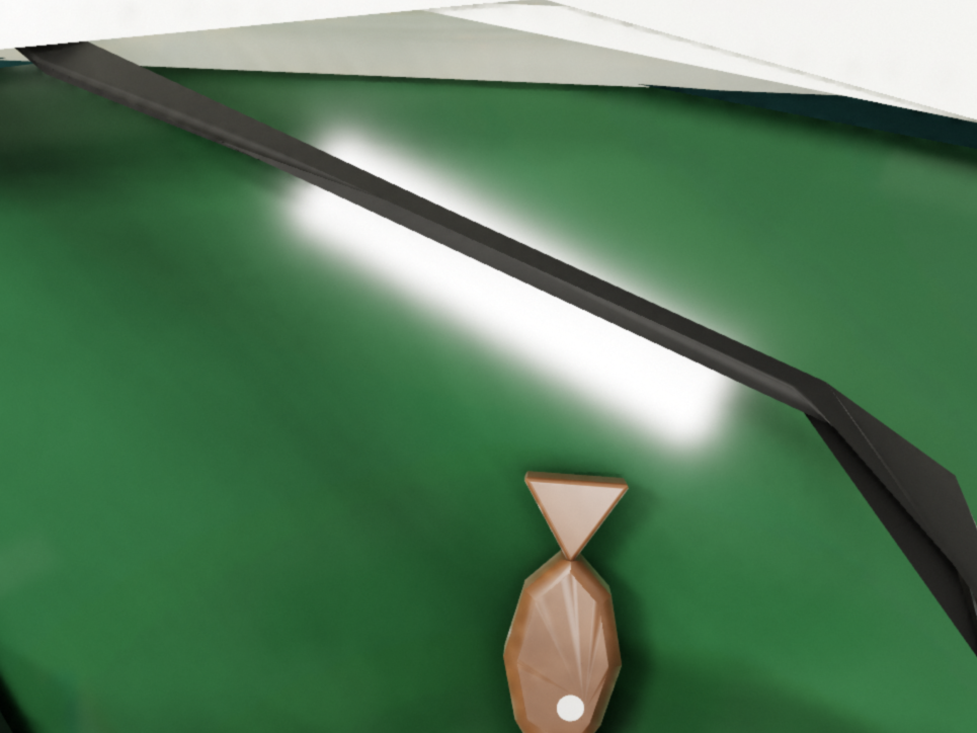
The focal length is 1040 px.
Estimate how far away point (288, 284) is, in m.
0.194
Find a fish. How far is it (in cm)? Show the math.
Location: (561, 599)
Opposite edges: (507, 636), (618, 645)
Size in pixels = √((618 - 507)² + (645 - 636)²) = 111 px
Real size ≈ 2.1 cm
Distance from the camera = focal length · real size / size in pixels = 1040 · 2.1 / 111 = 19.7 cm
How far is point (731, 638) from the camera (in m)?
0.204
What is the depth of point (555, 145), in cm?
19.1
